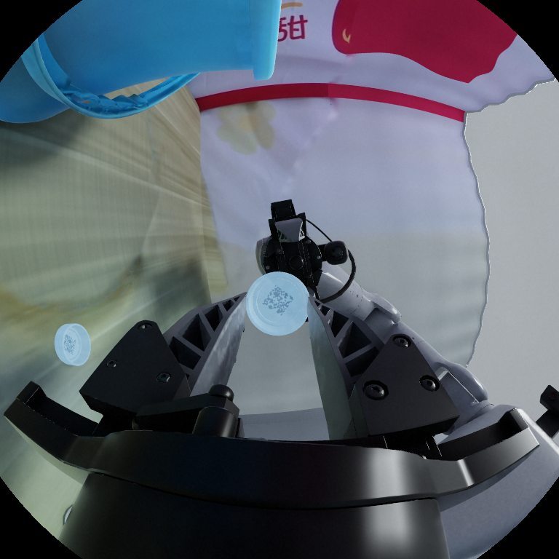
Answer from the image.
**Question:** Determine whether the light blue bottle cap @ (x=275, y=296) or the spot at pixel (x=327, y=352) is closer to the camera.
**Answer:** the spot at pixel (x=327, y=352)

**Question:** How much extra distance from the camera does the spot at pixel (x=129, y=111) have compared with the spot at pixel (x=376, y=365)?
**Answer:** ~56mm

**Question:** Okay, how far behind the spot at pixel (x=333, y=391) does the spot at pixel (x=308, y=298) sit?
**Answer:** ~51mm

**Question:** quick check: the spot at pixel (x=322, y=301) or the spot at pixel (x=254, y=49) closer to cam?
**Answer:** the spot at pixel (x=254, y=49)

